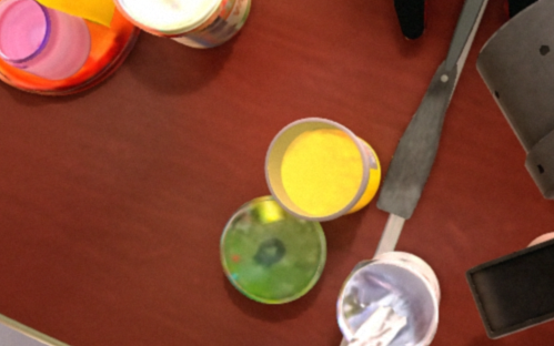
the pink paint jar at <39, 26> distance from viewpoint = 97.0 cm
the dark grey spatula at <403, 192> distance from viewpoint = 90.8 cm
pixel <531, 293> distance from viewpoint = 47.4 cm
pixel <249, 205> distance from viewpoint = 89.0 cm
